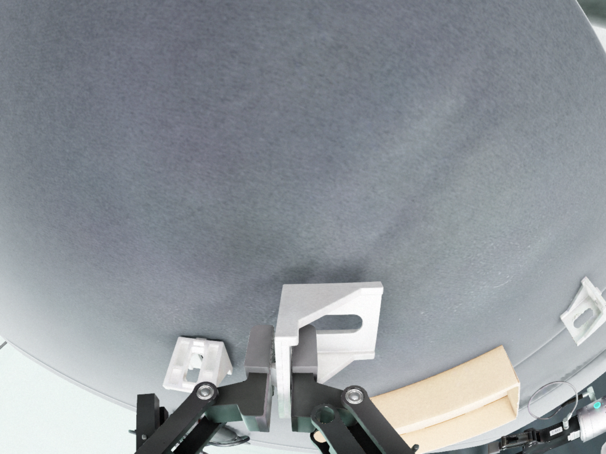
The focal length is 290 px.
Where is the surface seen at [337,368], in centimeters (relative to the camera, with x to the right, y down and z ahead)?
(1.4, 5.6, 10.6)

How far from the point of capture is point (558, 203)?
12.0cm

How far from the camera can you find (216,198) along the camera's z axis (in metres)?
0.121

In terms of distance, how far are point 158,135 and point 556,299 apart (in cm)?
28.9

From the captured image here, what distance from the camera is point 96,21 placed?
0.073 metres

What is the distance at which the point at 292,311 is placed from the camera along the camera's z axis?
91 mm

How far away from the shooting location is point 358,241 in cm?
13.4

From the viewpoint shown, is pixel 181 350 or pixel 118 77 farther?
pixel 181 350

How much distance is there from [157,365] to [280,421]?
16.4 cm

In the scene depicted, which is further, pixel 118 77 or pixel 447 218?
pixel 447 218

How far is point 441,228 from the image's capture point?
0.130m

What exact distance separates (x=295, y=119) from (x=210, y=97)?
32 millimetres

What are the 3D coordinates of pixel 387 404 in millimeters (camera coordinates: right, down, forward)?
(78, 164, 229)

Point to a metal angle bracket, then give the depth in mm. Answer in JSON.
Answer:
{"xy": [335, 345], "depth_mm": 116}

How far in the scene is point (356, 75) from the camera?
0.092m

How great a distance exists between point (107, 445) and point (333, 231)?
745 millimetres

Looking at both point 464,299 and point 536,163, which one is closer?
point 536,163

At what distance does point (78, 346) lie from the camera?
0.705ft
